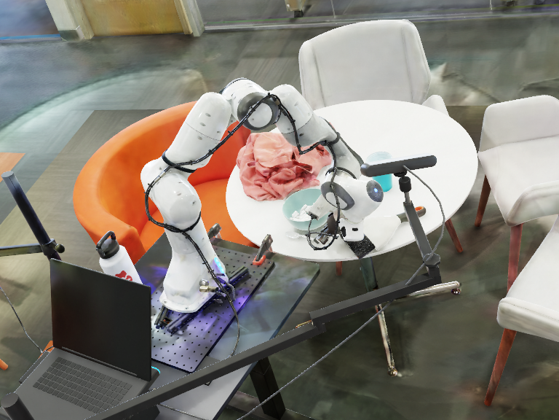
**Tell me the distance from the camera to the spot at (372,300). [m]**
about 1.67m

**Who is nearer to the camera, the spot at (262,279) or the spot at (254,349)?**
the spot at (254,349)

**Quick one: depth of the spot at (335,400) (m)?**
about 3.07m

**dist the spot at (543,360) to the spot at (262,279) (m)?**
about 1.22m

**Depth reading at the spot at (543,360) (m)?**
about 2.99m

